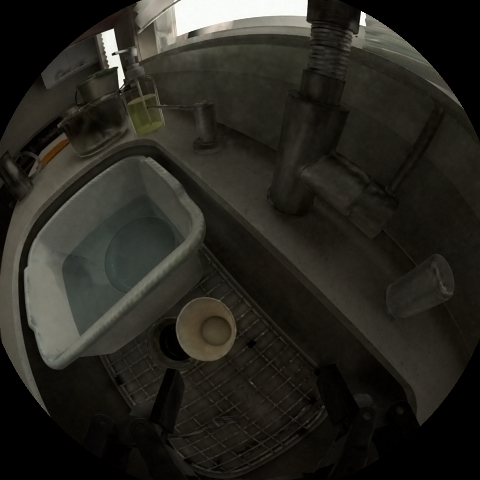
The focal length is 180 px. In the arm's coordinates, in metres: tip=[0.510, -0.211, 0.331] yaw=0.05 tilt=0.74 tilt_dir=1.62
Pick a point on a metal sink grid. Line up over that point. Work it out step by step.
Metal sink grid: pixel (250, 342)
Spot straight below the gripper: (244, 343)
Offset right in the picture ≈ 0.011 m
Offset up in the picture ≈ 0.002 m
Picture right, in the arm's axes = (cos(yaw), sin(yaw)) = (cos(0.05), sin(0.05)) = (0.999, 0.050)
Picture up, in the arm's axes = (-sin(yaw), cos(yaw)) = (-0.050, 0.999)
Move = offset right × picture right + offset up × picture up = 0.011 × (0.999, 0.050) + 0.002 × (-0.050, 0.999) = (0.011, 0.003) m
Target = tip + move = (0.510, -0.211) + (0.011, 0.003) = (0.521, -0.208) m
Distance to move = √(0.011² + 0.003²) = 0.011 m
Lined up before moving (within 0.02 m)? 0.011 < 0.02, so yes
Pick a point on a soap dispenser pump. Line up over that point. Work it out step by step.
Soap dispenser pump: pixel (131, 72)
Spot straight below the gripper: (244, 343)
Offset right in the picture ≈ -0.193 m
Offset up in the picture ≈ 0.356 m
Picture right, in the arm's axes = (cos(yaw), sin(yaw)) = (cos(0.05), sin(0.05)) = (0.999, 0.050)
Picture up, in the arm's axes = (-sin(yaw), cos(yaw)) = (-0.050, 0.999)
Move = offset right × picture right + offset up × picture up = -0.193 × (0.999, 0.050) + 0.356 × (-0.050, 0.999) = (-0.211, 0.346) m
Target = tip + move = (0.510, -0.211) + (-0.211, 0.346) = (0.299, 0.135) m
Distance to move = √((-0.211)² + 0.346²) = 0.405 m
Lined up before moving (within 0.02 m)? 0.405 ≥ 0.02, so no
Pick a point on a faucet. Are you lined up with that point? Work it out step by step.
Faucet: pixel (299, 169)
Spot straight below the gripper: (244, 343)
Offset right in the picture ≈ 0.040 m
Offset up in the picture ≈ 0.135 m
Picture right, in the arm's axes = (cos(yaw), sin(yaw)) = (cos(0.05), sin(0.05)) = (0.999, 0.050)
Picture up, in the arm's axes = (-sin(yaw), cos(yaw)) = (-0.050, 0.999)
Move = offset right × picture right + offset up × picture up = 0.040 × (0.999, 0.050) + 0.135 × (-0.050, 0.999) = (0.033, 0.137) m
Target = tip + move = (0.510, -0.211) + (0.033, 0.137) = (0.543, -0.074) m
Distance to move = √(0.033² + 0.137²) = 0.141 m
Lined up (within 0.02 m)? 0.141 ≥ 0.02, so no
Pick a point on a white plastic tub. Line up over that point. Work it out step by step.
White plastic tub: pixel (137, 232)
Spot straight below the gripper: (244, 343)
Offset right in the picture ≈ -0.225 m
Offset up in the picture ≈ 0.206 m
Picture right, in the arm's axes = (cos(yaw), sin(yaw)) = (cos(0.05), sin(0.05)) = (0.999, 0.050)
Picture up, in the arm's axes = (-sin(yaw), cos(yaw)) = (-0.050, 0.999)
Move = offset right × picture right + offset up × picture up = -0.225 × (0.999, 0.050) + 0.206 × (-0.050, 0.999) = (-0.235, 0.195) m
Target = tip + move = (0.510, -0.211) + (-0.235, 0.195) = (0.275, -0.016) m
Distance to move = √((-0.235)² + 0.195²) = 0.305 m
Lined up before moving (within 0.02 m)? 0.305 ≥ 0.02, so no
